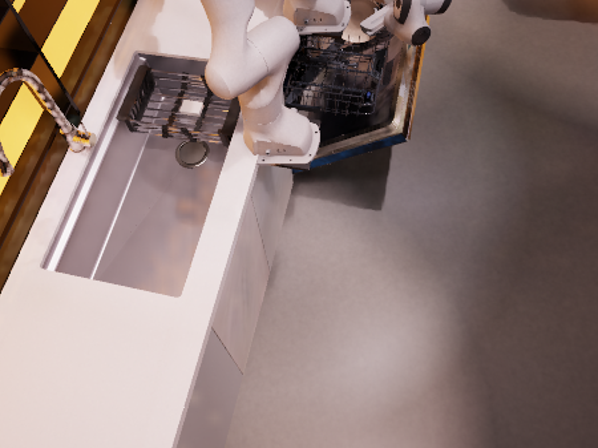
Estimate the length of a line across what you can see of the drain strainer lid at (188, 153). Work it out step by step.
Actual span ≈ 9.0 cm
Edge pixels: (179, 153), (205, 153)
Span in the image = 205 − 179 = 26 px
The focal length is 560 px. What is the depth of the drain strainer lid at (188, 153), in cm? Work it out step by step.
Distance from the camera = focal length × actual span ÷ span in the image = 560 × 9.0 ÷ 26 = 193.8 cm
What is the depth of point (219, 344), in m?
1.626
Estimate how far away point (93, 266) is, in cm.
174.2
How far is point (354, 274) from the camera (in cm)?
231.0
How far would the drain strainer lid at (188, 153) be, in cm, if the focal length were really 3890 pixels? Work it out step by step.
Distance from the camera = focal length × actual span ÷ span in the image = 3890 × 9.0 ÷ 26 = 1346.5 cm
